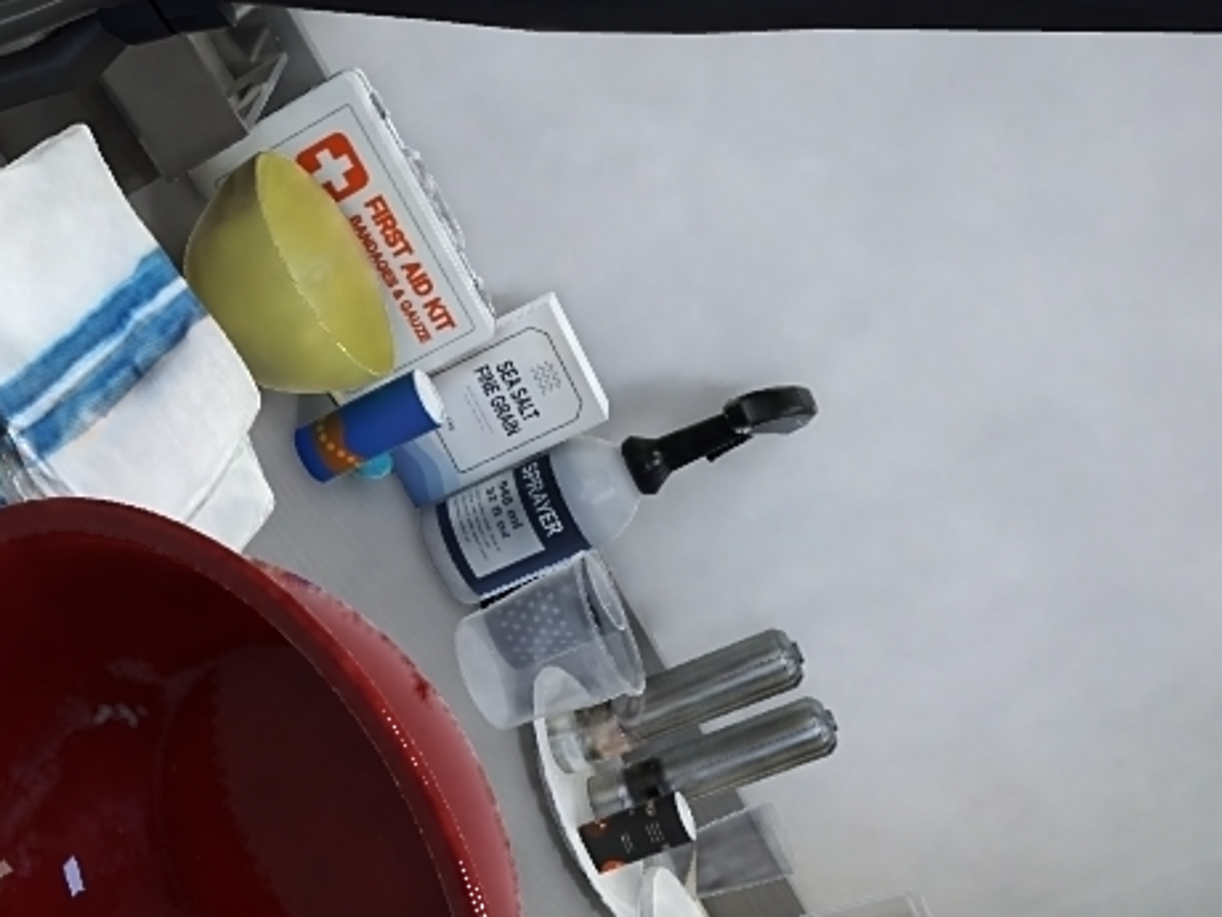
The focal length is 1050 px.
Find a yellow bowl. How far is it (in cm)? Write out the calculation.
Pixel: (317, 338)
Edge pixels: (220, 183), (360, 387)
Span in the image = √((360 - 220)² + (387 - 183)²) = 247 px
Physical span ≈ 13.9 cm
Depth = focal length × physical span / span in the image = 1050 × 13.9 / 247 = 59.1 cm
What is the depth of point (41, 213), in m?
0.405
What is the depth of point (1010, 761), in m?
1.065
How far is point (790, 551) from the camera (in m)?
0.952
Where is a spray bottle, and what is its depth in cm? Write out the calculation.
Pixel: (495, 530)
Edge pixels: (432, 563), (809, 389)
Span in the image = √((809 - 432)² + (563 - 389)²) = 415 px
Physical span ≈ 31.5 cm
Depth = focal length × physical span / span in the image = 1050 × 31.5 / 415 = 79.7 cm
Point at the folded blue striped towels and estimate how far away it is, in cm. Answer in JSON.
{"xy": [17, 314], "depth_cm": 38.4}
